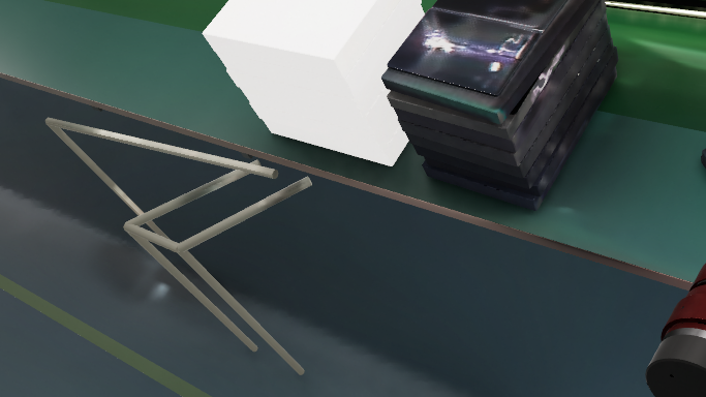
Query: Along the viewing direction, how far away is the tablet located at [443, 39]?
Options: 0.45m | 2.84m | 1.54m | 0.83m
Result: 1.54m
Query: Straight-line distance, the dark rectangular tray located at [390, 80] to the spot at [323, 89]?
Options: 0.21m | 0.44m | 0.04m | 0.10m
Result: 0.21m
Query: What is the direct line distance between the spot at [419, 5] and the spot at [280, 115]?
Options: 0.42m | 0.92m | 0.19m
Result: 0.42m
